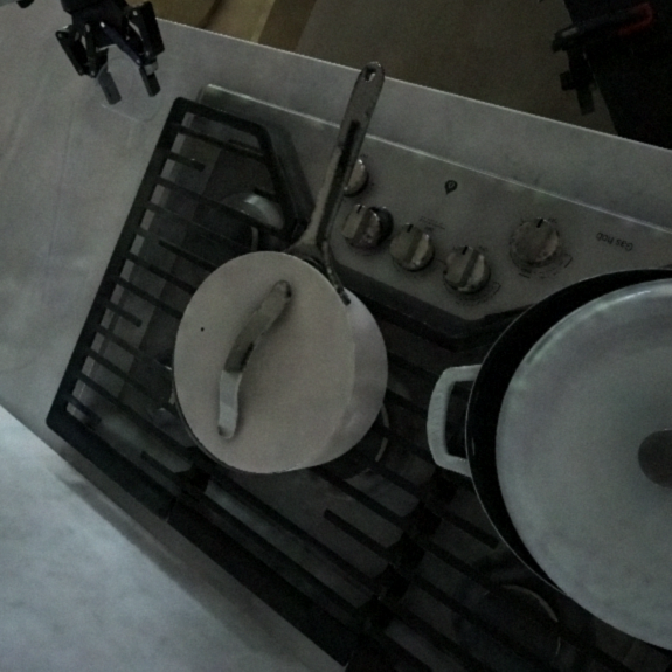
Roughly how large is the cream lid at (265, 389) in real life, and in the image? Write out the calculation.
Physical size ~ 20.0 cm
Edge pixels: (265, 251), (265, 473)
Size in the image = 473 - 251 = 222 px
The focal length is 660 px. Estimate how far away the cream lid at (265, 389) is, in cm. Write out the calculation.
Depth = focal length * physical size / size in the image = 660 * 20.0 / 222 = 59.5 cm
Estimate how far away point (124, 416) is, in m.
0.919
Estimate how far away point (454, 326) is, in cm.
66.3
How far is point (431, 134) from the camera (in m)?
0.708
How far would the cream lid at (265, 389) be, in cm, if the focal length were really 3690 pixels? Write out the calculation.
Depth = focal length * physical size / size in the image = 3690 * 20.0 / 222 = 332.4 cm
